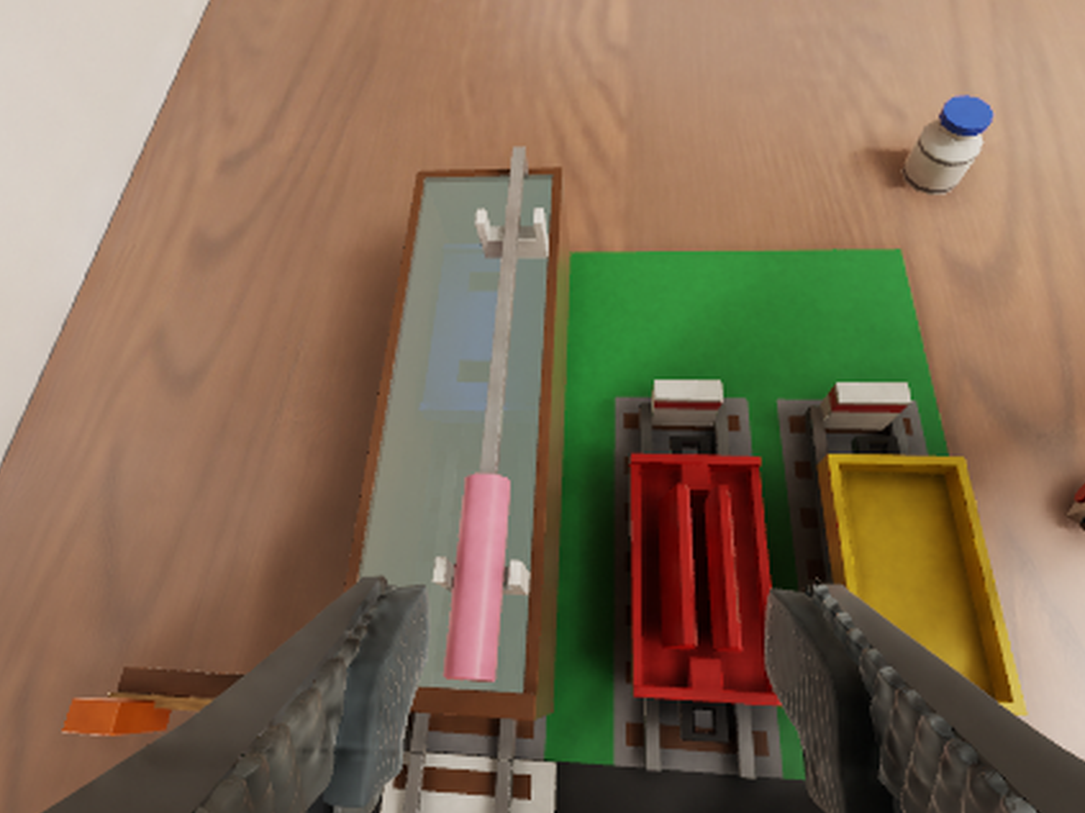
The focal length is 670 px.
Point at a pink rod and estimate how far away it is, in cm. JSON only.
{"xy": [483, 488], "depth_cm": 24.0}
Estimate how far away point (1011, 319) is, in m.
0.371
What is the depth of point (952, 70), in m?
0.458
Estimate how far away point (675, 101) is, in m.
0.470
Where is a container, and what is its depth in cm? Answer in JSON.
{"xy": [932, 150], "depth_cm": 38.9}
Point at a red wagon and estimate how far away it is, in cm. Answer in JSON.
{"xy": [675, 557], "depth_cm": 26.8}
